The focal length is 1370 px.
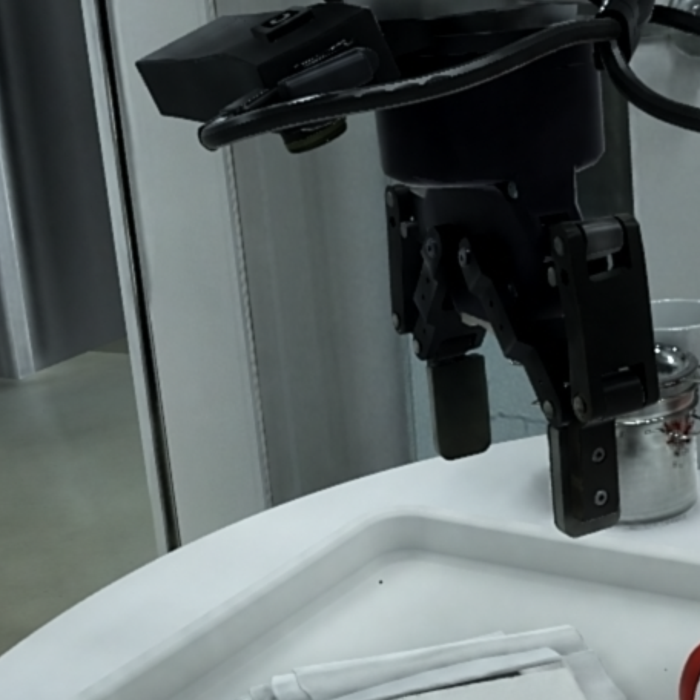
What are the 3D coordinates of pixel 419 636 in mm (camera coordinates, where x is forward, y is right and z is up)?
(689, 35, -143)

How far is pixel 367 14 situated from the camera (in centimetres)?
34.9

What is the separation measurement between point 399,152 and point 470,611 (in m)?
0.344

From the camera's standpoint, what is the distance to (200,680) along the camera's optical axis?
26.10 inches

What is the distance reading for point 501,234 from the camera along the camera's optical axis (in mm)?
434

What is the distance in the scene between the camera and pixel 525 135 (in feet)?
1.359

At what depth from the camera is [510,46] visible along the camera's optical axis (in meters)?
0.307

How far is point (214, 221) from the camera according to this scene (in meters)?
1.905

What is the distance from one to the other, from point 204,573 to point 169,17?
1.202 metres

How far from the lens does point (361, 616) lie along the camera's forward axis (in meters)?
0.718

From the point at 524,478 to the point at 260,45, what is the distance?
0.582 metres

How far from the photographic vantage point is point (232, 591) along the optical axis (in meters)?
0.780

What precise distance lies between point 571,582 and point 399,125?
369 mm

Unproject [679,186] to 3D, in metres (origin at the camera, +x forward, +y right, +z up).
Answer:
(1.546, 0.378, 0.188)

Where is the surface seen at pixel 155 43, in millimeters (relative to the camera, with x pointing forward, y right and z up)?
(1874, -265, 418)

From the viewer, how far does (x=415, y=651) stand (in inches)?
25.48

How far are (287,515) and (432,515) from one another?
0.452 ft
